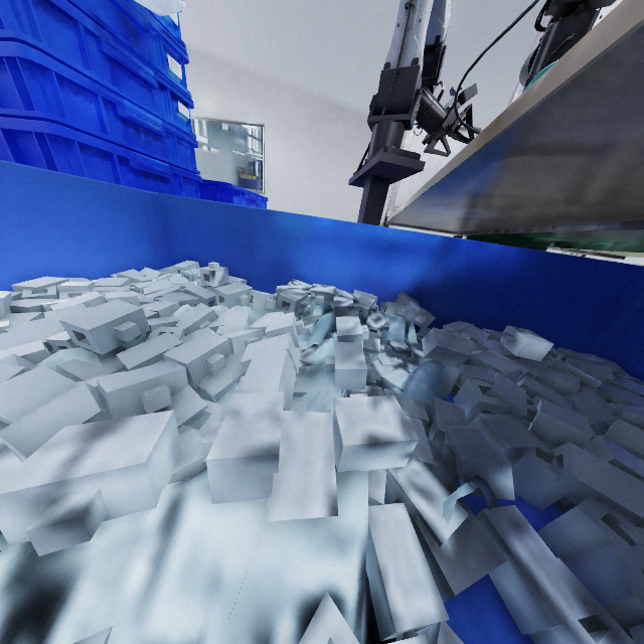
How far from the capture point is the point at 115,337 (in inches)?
3.84

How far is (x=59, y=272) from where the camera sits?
0.586 ft

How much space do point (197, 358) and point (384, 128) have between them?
1.622 ft

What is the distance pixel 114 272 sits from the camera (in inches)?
8.60

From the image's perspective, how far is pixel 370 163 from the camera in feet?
1.144

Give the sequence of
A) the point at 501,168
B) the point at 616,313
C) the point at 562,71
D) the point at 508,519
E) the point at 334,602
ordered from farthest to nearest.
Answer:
the point at 501,168 → the point at 616,313 → the point at 562,71 → the point at 508,519 → the point at 334,602

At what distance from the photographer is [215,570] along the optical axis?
4.5cm

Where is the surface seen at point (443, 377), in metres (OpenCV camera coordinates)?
(0.082, 0.038, 0.128)

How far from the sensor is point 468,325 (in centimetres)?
20.1

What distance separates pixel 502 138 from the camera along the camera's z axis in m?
0.181

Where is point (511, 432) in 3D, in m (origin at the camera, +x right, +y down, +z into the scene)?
(0.098, 0.057, 0.098)

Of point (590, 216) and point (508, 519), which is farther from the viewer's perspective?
point (590, 216)

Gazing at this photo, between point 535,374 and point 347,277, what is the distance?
182 millimetres

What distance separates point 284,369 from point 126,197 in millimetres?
299

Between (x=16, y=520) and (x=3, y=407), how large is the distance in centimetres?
5.4

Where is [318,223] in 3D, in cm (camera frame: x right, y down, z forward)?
(-0.4, -11.3, 21.7)

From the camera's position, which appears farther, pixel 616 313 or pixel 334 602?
pixel 616 313

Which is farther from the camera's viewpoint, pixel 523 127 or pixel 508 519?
pixel 523 127

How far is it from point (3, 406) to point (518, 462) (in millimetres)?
208

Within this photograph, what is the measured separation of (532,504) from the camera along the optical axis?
0.092 m

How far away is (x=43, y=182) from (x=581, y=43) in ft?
1.303

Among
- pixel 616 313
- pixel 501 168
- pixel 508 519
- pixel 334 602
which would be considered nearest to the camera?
pixel 334 602

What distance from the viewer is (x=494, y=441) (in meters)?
0.095
